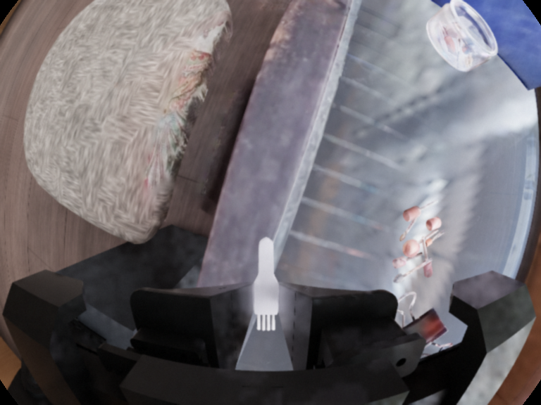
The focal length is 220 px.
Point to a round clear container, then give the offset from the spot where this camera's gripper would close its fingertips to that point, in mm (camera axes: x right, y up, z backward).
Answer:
(460, 45), offset (184, 203, 9)

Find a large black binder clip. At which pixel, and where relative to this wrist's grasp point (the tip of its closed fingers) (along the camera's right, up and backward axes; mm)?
(427, 324), offset (156, -69, -31)

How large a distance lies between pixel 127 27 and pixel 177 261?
1.400 ft

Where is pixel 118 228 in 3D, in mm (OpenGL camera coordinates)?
(-206, -36, -253)

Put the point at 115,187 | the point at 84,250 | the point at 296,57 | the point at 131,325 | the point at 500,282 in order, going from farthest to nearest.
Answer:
the point at 84,250 → the point at 115,187 → the point at 131,325 → the point at 296,57 → the point at 500,282

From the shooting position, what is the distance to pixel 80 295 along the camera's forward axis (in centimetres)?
4.5

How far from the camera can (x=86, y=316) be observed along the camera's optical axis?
0.174 m

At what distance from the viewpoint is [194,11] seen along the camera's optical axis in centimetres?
22.6

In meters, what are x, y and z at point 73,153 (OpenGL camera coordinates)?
(-0.299, 0.074, -0.240)

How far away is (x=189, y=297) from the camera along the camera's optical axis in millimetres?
57

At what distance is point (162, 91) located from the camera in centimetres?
23.4

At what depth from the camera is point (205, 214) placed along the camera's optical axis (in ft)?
1.906

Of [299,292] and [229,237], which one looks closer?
[299,292]

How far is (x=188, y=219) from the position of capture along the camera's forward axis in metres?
0.582

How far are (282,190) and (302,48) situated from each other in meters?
0.122

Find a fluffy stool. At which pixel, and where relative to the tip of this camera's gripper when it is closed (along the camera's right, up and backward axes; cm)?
(97,121), offset (-24.6, 16.8, -10.9)

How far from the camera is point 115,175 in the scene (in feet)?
0.798

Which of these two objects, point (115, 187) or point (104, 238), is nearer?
point (115, 187)

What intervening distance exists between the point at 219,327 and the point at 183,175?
568 mm

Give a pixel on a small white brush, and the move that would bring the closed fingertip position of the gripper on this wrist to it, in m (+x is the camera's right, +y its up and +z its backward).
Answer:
(265,270), offset (-0.001, 0.013, 0.006)
